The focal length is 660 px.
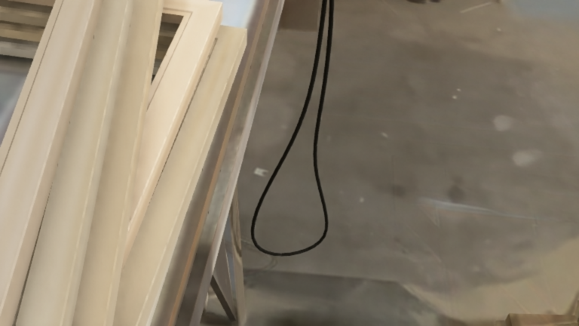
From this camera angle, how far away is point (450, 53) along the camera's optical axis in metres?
1.928

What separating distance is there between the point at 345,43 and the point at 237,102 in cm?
149.2

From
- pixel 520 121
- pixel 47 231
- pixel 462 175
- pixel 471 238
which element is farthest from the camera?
pixel 520 121

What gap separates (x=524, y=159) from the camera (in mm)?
1643

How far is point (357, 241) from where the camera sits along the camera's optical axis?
1443mm

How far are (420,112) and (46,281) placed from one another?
1.560 meters

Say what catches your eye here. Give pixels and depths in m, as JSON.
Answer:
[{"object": "black power cord", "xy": [332, 9], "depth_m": 0.813}]

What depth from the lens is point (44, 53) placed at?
0.337 m

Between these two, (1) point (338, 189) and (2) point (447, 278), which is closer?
(2) point (447, 278)

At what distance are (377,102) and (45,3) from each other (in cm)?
136.7

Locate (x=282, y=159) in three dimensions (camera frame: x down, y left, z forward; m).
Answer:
(-0.005, 0.010, 0.959)

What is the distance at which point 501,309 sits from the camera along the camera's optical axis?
1345mm

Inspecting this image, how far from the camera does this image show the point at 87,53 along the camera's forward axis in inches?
14.06

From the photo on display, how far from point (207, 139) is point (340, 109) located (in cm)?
136.4

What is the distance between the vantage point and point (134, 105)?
1.171 feet

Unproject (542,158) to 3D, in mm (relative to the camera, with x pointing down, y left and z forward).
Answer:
(-12, -632, 1650)

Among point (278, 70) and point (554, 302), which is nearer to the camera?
point (554, 302)

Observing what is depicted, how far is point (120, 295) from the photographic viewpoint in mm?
307
